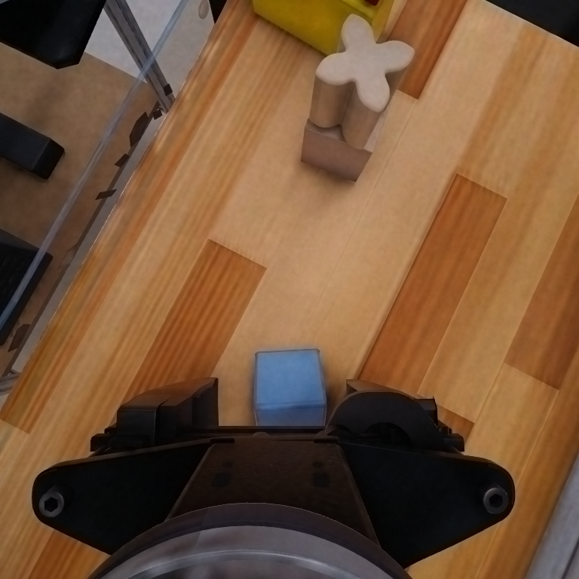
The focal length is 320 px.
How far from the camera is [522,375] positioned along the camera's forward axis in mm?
152

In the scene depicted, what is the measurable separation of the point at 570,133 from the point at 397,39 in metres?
0.097

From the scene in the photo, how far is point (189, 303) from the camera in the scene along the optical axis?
0.495 feet

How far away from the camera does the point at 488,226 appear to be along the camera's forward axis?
0.513 ft

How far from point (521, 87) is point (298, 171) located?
11.9cm

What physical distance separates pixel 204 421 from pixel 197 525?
0.086m

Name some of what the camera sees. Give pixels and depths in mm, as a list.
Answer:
- wooden plus-shaped block (366, 75): 100 mm

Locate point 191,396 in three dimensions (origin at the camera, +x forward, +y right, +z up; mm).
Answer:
(97, -29, -32)

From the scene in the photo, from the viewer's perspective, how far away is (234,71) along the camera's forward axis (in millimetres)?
159

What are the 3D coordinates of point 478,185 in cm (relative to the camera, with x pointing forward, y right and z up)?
(15.8, 9.2, 5.1)

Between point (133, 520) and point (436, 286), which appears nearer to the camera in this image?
point (133, 520)

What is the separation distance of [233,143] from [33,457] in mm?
170

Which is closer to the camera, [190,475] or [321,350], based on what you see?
[190,475]

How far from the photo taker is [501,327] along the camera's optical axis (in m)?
0.153

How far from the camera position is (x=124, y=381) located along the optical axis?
148 mm

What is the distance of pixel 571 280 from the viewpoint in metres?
0.156

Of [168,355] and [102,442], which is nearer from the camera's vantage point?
[102,442]

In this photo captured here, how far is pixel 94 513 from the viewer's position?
68 mm
